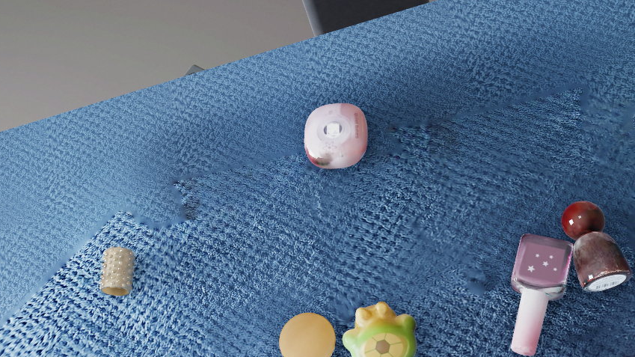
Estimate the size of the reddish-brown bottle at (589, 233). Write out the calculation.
Real span ≈ 6.0 cm
Endpoints: (577, 201), (610, 288)
Apparent span = √((610 − 577)² + (288 − 201)²) = 93 px
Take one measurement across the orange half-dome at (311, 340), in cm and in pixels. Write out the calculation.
Real span ≈ 4.0 cm
Endpoints: (278, 340), (335, 340)
Apparent span = 335 − 278 = 57 px
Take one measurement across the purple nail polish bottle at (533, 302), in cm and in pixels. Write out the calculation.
Real span ≈ 8.1 cm
Endpoints: (522, 354), (548, 237)
Apparent span = √((548 − 522)² + (354 − 237)²) = 120 px
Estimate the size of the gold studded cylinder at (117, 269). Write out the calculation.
Real span ≈ 4.0 cm
Endpoints: (114, 295), (120, 247)
Apparent span = √((120 − 114)² + (295 − 247)²) = 48 px
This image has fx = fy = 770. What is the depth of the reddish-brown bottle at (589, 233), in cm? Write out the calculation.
Distance = focal length × real span / apparent span = 770 × 6.0 / 93 = 49.7 cm
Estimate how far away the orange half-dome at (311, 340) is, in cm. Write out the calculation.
Distance = focal length × real span / apparent span = 770 × 4.0 / 57 = 54.0 cm
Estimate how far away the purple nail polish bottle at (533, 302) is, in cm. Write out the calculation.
Distance = focal length × real span / apparent span = 770 × 8.1 / 120 = 52.0 cm
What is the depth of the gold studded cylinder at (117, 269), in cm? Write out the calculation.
Distance = focal length × real span / apparent span = 770 × 4.0 / 48 = 64.2 cm
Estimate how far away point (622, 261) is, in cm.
48.6
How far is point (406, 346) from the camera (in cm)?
50.7
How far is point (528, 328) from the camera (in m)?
0.49
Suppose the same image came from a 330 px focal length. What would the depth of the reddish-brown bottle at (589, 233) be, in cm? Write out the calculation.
Distance = focal length × real span / apparent span = 330 × 6.0 / 93 = 21.3 cm
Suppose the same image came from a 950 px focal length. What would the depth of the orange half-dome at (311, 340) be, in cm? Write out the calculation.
Distance = focal length × real span / apparent span = 950 × 4.0 / 57 = 66.7 cm
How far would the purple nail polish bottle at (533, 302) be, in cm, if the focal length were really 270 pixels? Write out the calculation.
Distance = focal length × real span / apparent span = 270 × 8.1 / 120 = 18.2 cm
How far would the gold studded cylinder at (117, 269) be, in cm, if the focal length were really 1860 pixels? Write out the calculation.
Distance = focal length × real span / apparent span = 1860 × 4.0 / 48 = 155.0 cm
